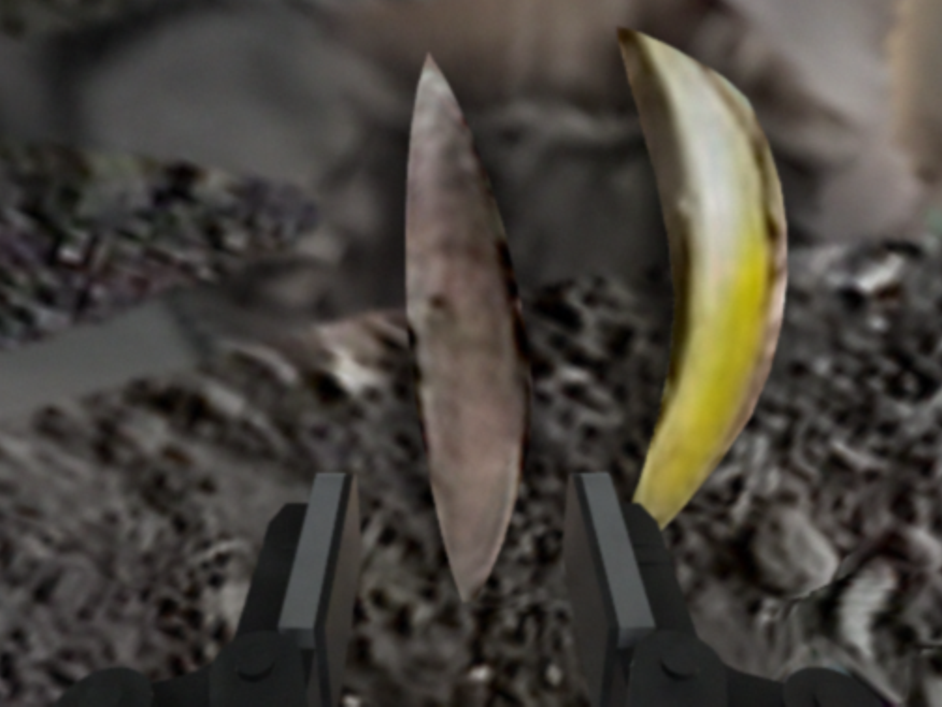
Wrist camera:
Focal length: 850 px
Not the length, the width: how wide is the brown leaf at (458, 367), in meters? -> 0.025
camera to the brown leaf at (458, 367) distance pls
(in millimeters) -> 185
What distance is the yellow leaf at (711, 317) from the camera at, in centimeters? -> 17.8
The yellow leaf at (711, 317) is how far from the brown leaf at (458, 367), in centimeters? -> 5.4
